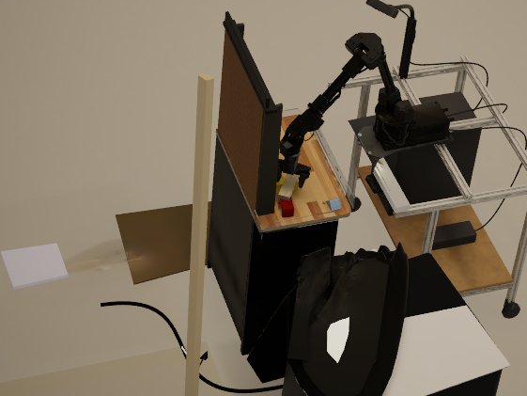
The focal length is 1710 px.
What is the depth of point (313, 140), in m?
4.619
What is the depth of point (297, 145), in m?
4.312
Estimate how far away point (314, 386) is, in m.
4.030
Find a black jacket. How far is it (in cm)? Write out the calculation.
Position in the image: (368, 301)
Endpoints: (280, 302), (401, 328)
Apparent size = sqrt((401 - 280)**2 + (328 - 302)**2) = 124 px
True size ~ 31.1 cm
Depth = focal length * true size / apparent size = 1710 * 31.1 / 124 = 428.9 cm
